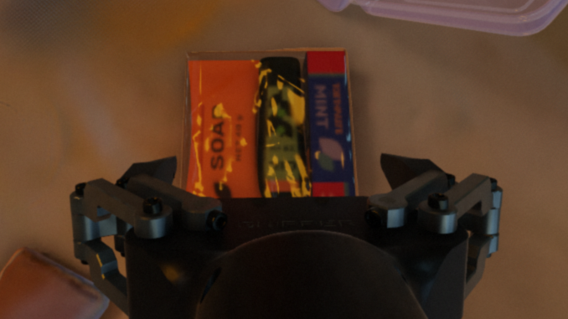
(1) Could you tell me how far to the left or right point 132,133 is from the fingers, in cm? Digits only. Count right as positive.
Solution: -8.5
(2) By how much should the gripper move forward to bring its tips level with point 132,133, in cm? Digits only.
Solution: 3.0
